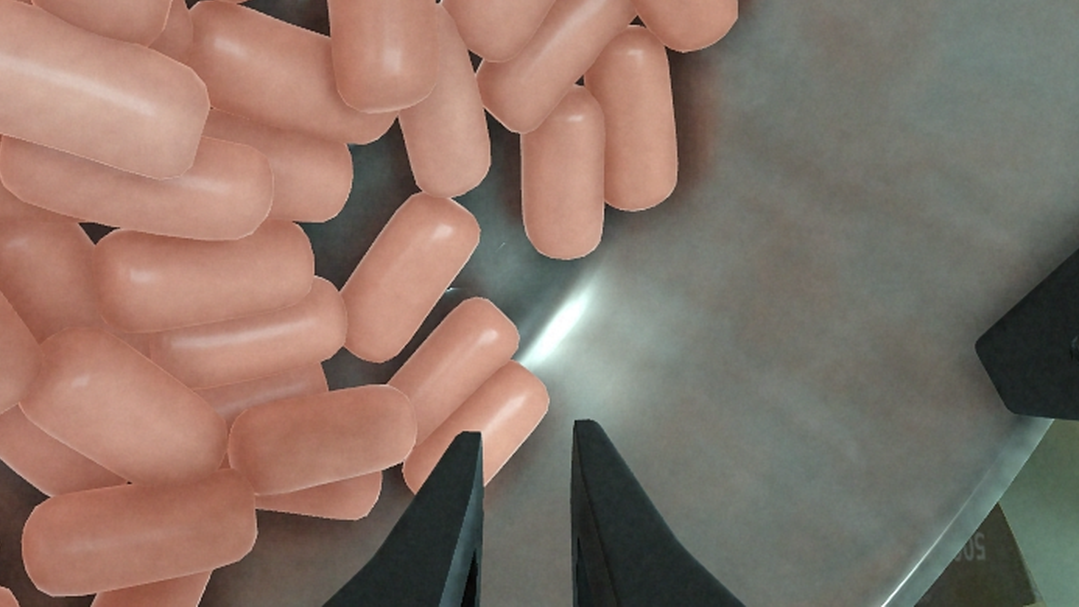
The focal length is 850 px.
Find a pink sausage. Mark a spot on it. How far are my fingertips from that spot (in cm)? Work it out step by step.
Where the fingertips would meet: at (527, 460), depth ≈ 11.5 cm
Pink sausage: at (553, 173), depth ≈ 18.3 cm
Forward = object depth - fingertip depth = 18.3 - 11.5 = 6.8 cm
Right of the fingertips ≈ 0.6 cm
Down from the fingertips ≈ -4.7 cm
Total distance = √(forward² + right² + down²) = √(6.8² + 0.6² + (-4.7)²) = 8.3 cm
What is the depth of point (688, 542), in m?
0.19
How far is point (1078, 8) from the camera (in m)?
0.13
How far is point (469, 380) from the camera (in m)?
0.20
